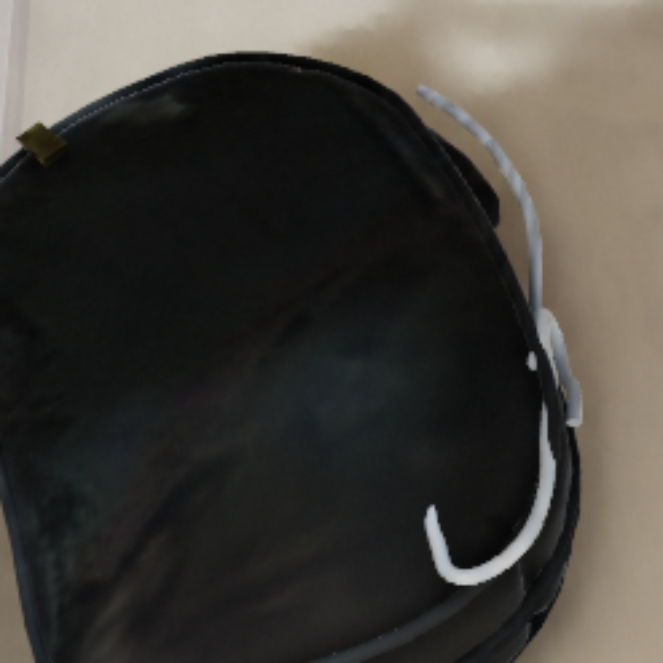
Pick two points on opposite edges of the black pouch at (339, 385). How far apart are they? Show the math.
Actual size ~ 14.9 cm
Edge pixels: (0, 499), (533, 321)
Size in pixels = sqrt((533 - 0)**2 + (499 - 321)**2) = 562 px
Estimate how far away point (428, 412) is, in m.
0.366
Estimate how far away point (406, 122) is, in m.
0.436
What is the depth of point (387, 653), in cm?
35.3
